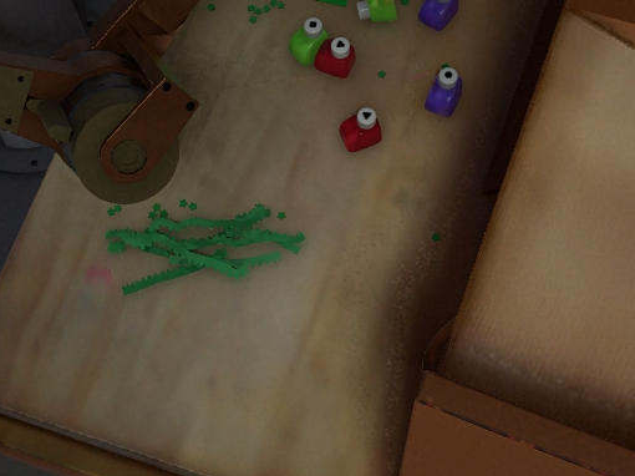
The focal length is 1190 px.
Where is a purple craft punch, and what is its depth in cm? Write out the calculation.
Position in the image: (436, 104)
Endpoints: (435, 113), (456, 71)
Span in the image = √((456 - 435)² + (113 - 71)²) = 47 px
Physical span ≈ 3.8 cm
Depth = focal length × physical span / span in the image = 1190 × 3.8 / 47 = 96.2 cm
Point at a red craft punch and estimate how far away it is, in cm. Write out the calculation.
Position in the image: (359, 137)
Endpoints: (341, 137), (378, 123)
Span in the image = √((378 - 341)² + (137 - 123)²) = 40 px
Physical span ≈ 3.2 cm
Depth = focal length × physical span / span in the image = 1190 × 3.2 / 40 = 95.2 cm
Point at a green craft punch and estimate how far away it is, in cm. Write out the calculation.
Position in the image: (305, 49)
Endpoints: (295, 58), (322, 26)
Span in the image = √((322 - 295)² + (58 - 26)²) = 42 px
Physical span ≈ 3.7 cm
Depth = focal length × physical span / span in the image = 1190 × 3.7 / 42 = 104.8 cm
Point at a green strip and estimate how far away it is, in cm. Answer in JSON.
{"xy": [264, 212], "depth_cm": 96.1}
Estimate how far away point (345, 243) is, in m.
0.950
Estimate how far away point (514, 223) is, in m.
0.632
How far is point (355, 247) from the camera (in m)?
0.948
